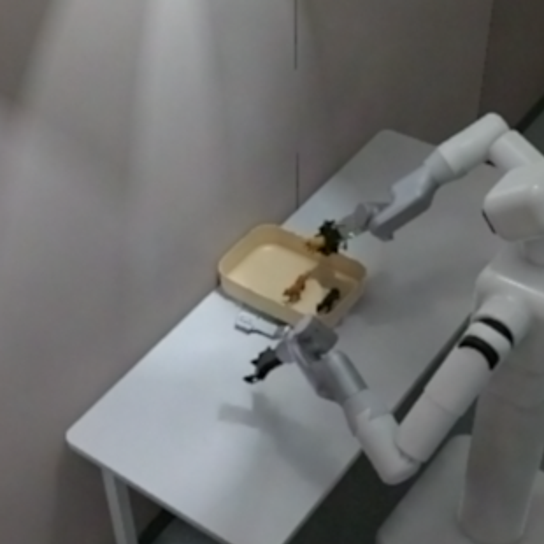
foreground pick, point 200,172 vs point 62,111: point 62,111
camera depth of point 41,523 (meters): 2.59
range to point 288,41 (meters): 2.72
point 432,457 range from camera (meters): 3.37
